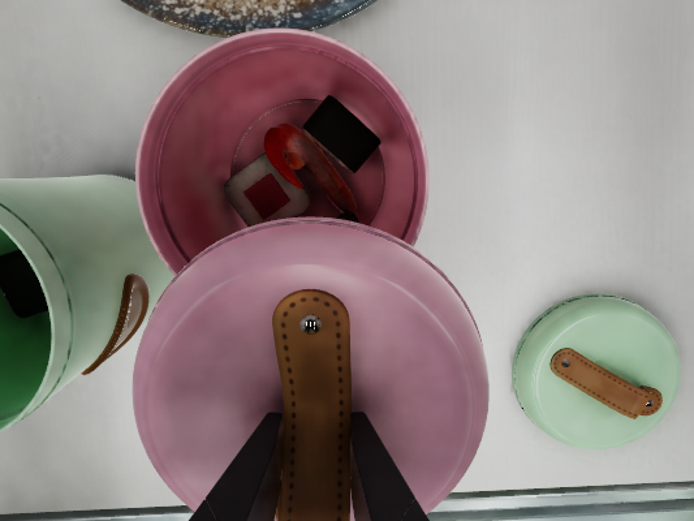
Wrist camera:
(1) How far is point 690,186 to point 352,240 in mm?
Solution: about 307 mm
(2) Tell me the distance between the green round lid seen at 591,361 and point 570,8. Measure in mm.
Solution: about 228 mm
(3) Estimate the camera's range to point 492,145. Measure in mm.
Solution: about 321 mm
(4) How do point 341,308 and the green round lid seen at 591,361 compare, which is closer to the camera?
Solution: point 341,308
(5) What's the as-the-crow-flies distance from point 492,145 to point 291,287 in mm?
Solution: about 239 mm
